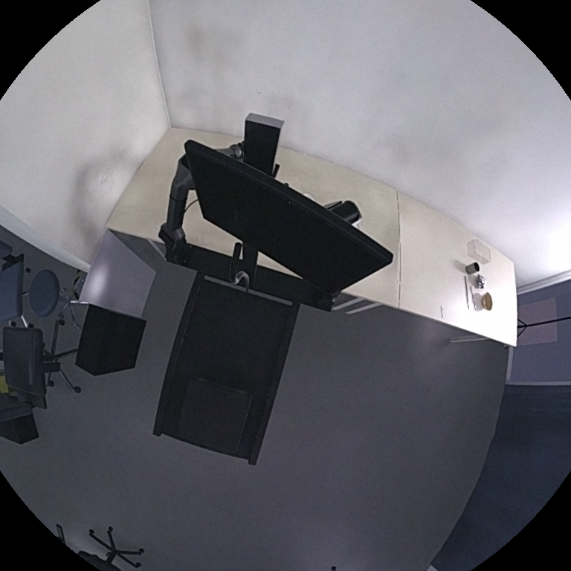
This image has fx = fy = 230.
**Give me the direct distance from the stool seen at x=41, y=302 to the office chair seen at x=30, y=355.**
37.9 cm

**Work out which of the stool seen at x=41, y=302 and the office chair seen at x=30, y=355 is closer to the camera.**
the office chair

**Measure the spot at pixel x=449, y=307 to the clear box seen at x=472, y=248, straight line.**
47.5 cm

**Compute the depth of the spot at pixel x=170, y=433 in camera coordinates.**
72.1 cm

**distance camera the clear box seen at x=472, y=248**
116.8 cm

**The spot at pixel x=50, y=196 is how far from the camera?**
47.6 cm

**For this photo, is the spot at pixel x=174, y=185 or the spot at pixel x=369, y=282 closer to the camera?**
the spot at pixel x=174, y=185

